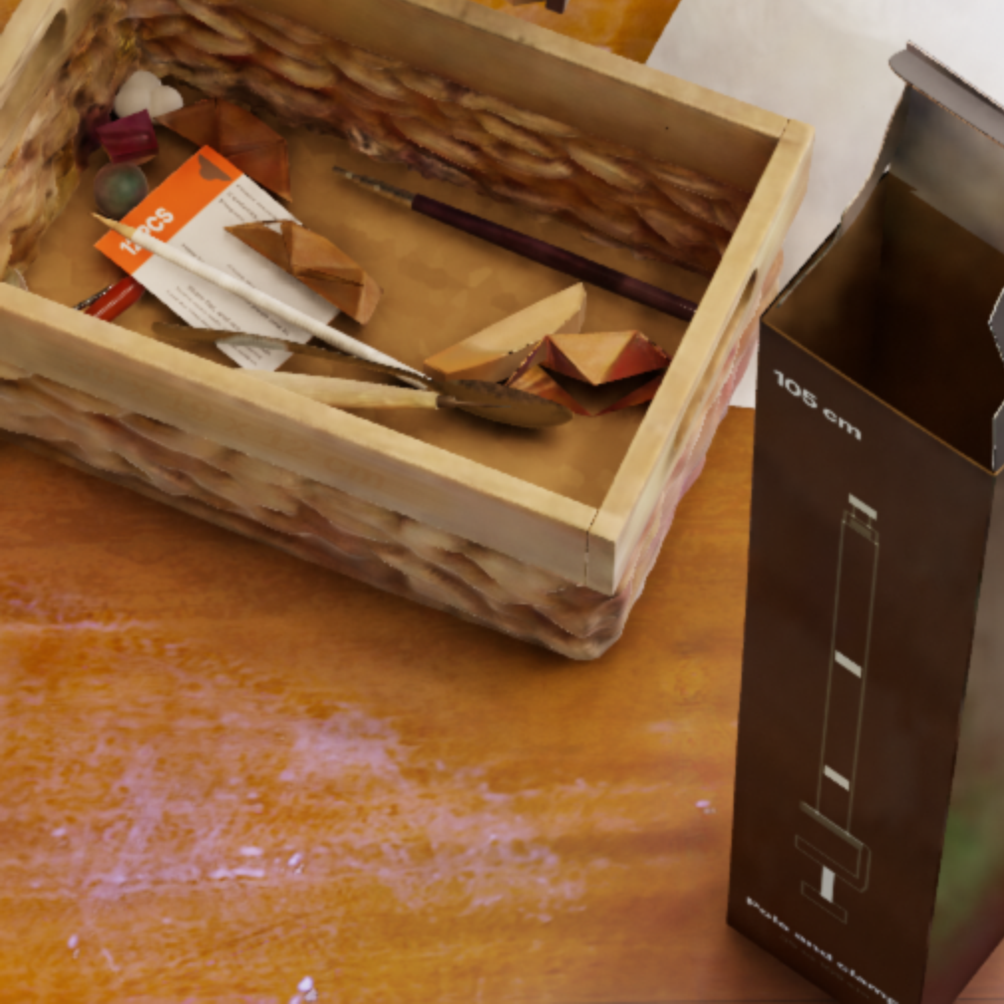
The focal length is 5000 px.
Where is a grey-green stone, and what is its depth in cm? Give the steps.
Position in the image: (110, 189)
Edge pixels: (97, 208), (138, 167)
Size in pixels = sqrt((138 - 97)^2 + (208 - 167)^2) = 58 px
True size: about 2.3 cm
Depth = focal length * true size / size in pixels = 5000 * 2.3 / 58 = 198.3 cm
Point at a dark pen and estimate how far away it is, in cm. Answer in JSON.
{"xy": [623, 289], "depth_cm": 196.5}
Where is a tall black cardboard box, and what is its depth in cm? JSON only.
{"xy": [879, 718], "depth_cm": 161.9}
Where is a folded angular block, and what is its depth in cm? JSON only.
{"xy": [617, 352], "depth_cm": 193.0}
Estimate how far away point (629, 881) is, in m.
1.848
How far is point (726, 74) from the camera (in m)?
1.962
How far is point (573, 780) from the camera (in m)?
1.869
